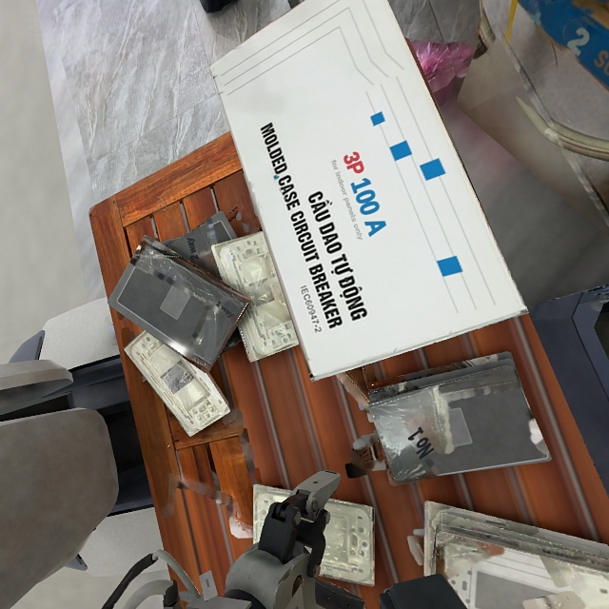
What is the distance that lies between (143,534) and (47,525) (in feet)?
1.308

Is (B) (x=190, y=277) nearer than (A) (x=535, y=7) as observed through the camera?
Yes

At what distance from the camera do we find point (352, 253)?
0.244 metres

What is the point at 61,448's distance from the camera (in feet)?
1.158

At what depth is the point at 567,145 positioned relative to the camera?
1.849 ft

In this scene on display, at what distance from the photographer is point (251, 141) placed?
27.5cm

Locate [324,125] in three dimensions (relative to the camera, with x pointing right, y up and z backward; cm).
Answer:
(1.6, 14.3, -25.6)

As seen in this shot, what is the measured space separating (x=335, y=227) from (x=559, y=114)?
1.983ft

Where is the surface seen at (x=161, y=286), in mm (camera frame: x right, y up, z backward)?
(-149, 18, -335)

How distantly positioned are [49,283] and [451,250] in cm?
149.4

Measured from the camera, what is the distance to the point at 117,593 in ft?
0.595

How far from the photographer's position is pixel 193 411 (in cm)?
36.5

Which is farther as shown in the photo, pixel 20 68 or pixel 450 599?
pixel 20 68

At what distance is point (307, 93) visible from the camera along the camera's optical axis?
0.858 ft

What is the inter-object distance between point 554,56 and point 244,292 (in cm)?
61.9

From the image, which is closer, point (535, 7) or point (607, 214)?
point (535, 7)

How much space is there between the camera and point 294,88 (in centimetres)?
26.5
